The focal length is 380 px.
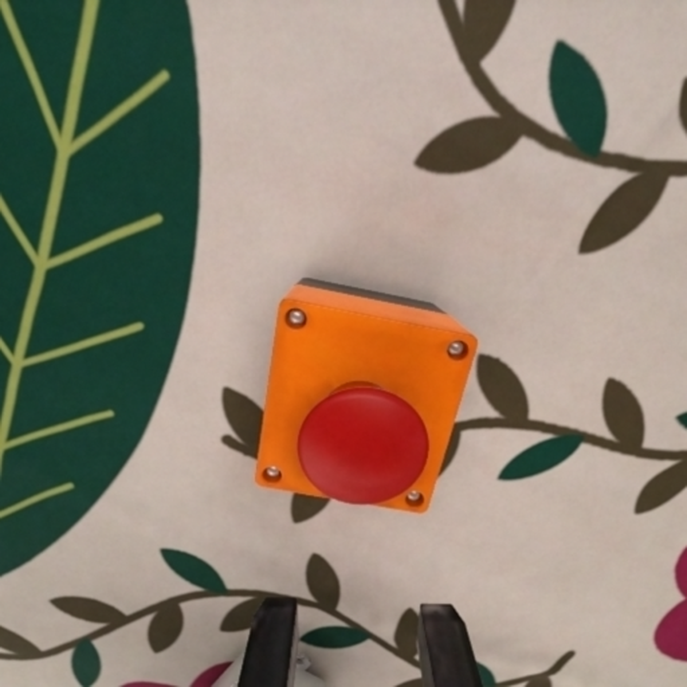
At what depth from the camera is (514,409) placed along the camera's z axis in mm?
212

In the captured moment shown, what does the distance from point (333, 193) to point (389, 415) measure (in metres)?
0.11

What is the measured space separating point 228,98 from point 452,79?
9.8cm

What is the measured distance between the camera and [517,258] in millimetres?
189

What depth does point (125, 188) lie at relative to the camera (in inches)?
7.06

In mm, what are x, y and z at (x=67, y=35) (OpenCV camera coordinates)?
(-116, -130, 162)

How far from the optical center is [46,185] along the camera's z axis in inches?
7.06

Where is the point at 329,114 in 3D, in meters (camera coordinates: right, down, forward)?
(-0.006, -0.101, 0.170)

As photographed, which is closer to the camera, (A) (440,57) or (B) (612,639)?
(A) (440,57)

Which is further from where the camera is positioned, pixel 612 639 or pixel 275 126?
pixel 612 639

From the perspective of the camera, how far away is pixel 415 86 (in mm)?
168

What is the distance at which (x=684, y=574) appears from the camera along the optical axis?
24.7 cm

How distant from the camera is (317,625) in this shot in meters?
0.26

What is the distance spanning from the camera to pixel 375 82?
0.17 metres

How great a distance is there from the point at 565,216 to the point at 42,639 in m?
0.42

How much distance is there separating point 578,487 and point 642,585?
9.3 cm

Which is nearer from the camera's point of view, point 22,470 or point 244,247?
point 244,247
